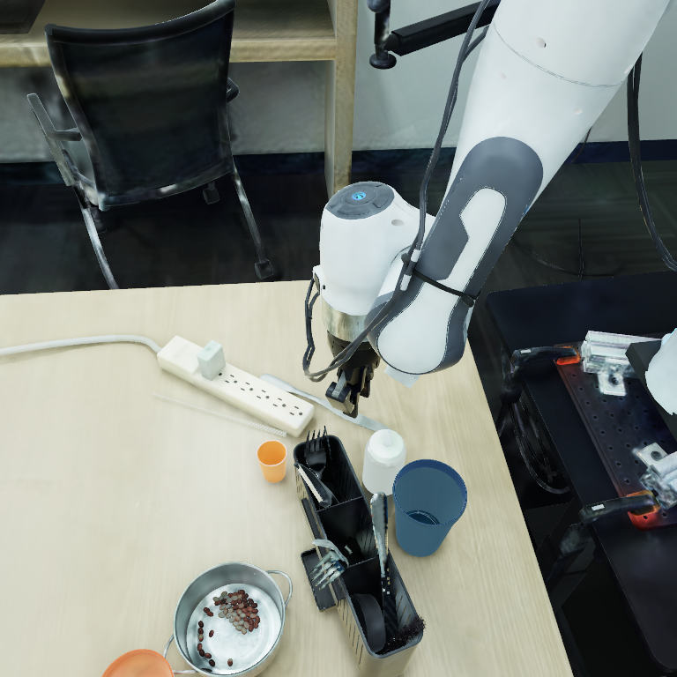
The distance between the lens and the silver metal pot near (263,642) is 28.3 in.
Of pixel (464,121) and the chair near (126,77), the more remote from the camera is the chair near (126,77).
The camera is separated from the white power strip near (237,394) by 36.2 in.
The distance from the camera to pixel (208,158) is 69.3 in.
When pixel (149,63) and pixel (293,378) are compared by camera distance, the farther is pixel (149,63).
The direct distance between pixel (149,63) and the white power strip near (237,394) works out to 36.9 in.
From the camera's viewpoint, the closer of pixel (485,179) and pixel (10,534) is pixel (485,179).
